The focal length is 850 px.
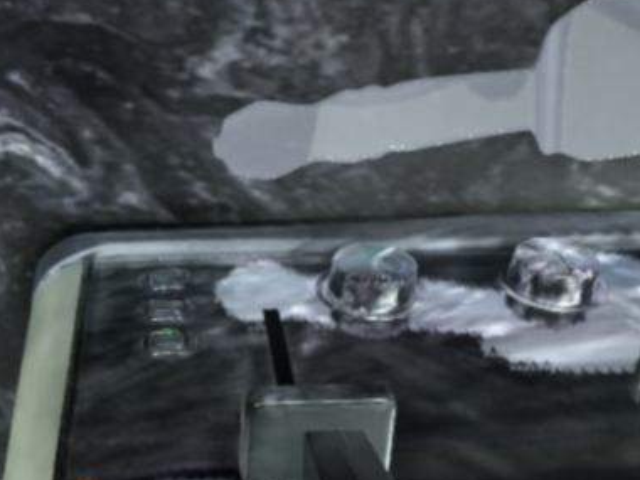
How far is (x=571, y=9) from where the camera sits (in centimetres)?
29.2

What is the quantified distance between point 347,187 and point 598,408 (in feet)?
0.39

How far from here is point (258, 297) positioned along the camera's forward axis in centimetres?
25.9

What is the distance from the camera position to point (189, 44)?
27.4cm

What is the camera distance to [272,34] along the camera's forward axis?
0.28 meters

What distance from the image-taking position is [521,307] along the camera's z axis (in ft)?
0.86

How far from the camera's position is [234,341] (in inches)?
9.39

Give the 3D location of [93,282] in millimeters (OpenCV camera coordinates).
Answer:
(-72, 13, 261)

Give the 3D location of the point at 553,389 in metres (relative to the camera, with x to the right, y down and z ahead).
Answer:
(0.060, 0.039, 0.229)

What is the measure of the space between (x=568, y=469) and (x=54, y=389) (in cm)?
12.9

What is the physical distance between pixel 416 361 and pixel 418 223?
78mm

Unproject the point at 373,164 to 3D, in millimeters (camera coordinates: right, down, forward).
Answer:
(18, -27, 305)

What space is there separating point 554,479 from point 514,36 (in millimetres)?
152

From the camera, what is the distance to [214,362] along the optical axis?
0.752 feet

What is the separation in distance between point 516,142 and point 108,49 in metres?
0.14

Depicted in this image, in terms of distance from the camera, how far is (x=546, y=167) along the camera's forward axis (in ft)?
1.04

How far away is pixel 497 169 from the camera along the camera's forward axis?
0.31 meters
